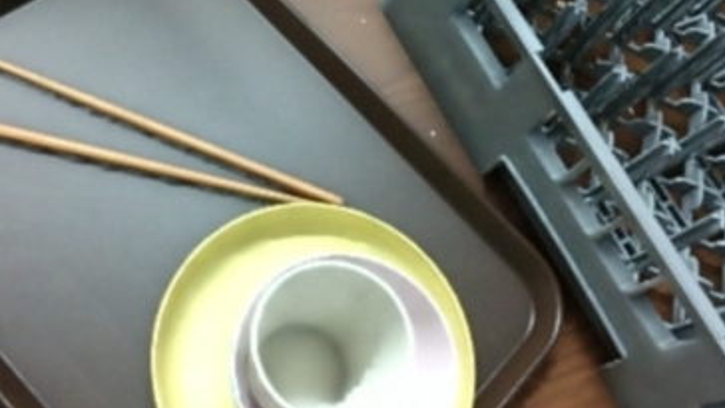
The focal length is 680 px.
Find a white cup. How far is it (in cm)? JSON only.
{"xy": [349, 333], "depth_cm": 37.0}
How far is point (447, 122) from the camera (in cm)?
49.6
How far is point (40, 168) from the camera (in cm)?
40.8
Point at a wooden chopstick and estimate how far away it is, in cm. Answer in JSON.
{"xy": [293, 184], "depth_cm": 43.4}
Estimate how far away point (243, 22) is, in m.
0.48
